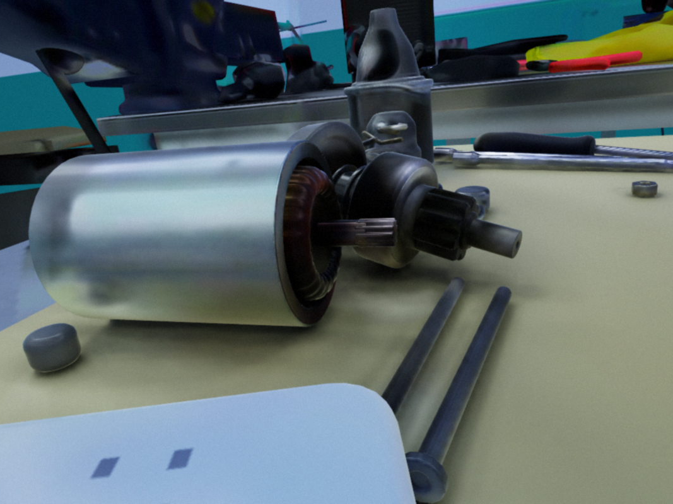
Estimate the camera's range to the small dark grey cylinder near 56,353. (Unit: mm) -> 165mm
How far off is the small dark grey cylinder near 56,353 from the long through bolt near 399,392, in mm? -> 115mm
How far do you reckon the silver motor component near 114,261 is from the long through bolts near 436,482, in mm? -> 118mm
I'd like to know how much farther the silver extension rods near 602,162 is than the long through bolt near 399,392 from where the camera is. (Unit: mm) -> 218mm
